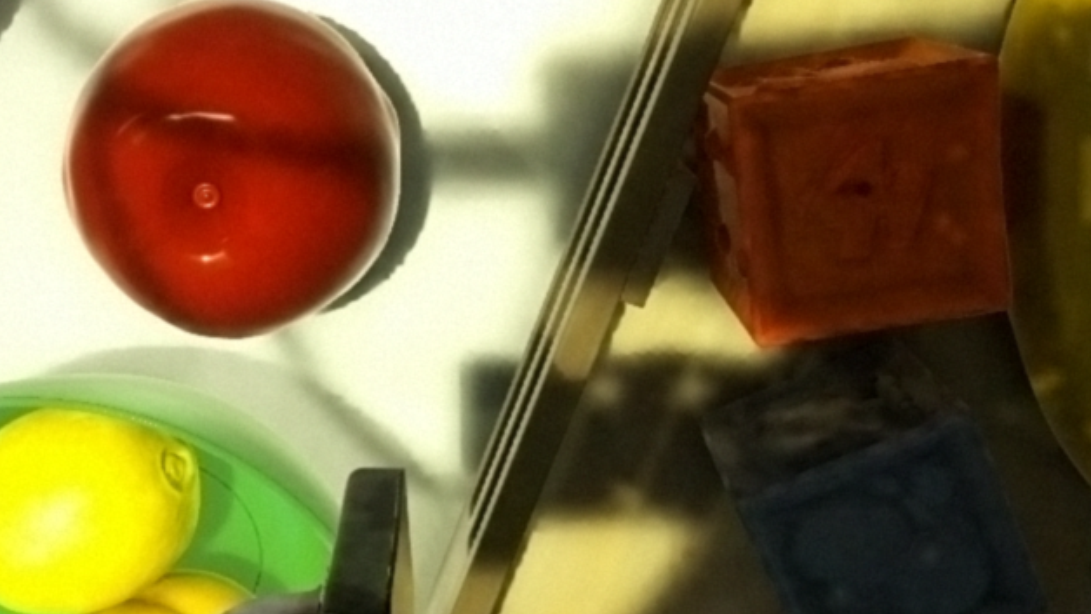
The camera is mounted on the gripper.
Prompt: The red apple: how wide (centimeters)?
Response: 7.1 cm

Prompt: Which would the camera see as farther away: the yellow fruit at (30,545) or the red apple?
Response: the yellow fruit

